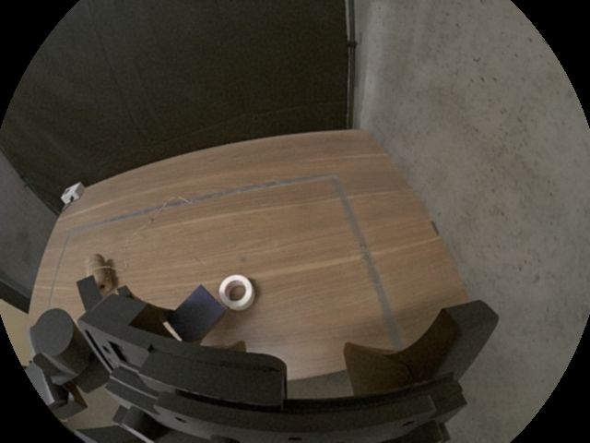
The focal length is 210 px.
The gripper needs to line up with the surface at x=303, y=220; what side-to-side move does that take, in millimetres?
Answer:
16 millimetres right
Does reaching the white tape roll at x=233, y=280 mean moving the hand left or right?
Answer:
left
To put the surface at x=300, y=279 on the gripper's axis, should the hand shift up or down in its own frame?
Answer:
down
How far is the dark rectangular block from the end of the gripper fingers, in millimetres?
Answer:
233 millimetres
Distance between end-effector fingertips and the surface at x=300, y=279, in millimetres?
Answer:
286 millimetres
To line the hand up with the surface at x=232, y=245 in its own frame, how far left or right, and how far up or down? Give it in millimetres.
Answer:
148 millimetres left; 58 millimetres down
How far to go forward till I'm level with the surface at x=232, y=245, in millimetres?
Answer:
331 millimetres
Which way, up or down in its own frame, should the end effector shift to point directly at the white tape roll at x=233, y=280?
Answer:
down
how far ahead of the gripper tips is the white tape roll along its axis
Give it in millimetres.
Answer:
238 millimetres
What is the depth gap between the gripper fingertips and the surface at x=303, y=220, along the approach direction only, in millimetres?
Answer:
384 millimetres
